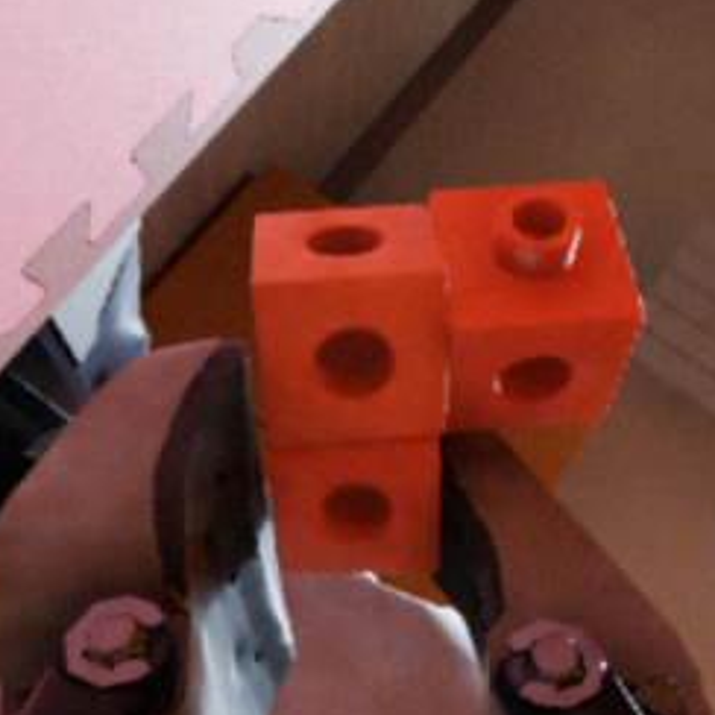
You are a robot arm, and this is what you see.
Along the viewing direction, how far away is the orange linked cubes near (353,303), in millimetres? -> The camera is 94 millimetres from the orange linked cubes near (353,303).
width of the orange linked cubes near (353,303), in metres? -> About 0.03 metres, judging by the image.
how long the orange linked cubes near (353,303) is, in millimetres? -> around 39 millimetres
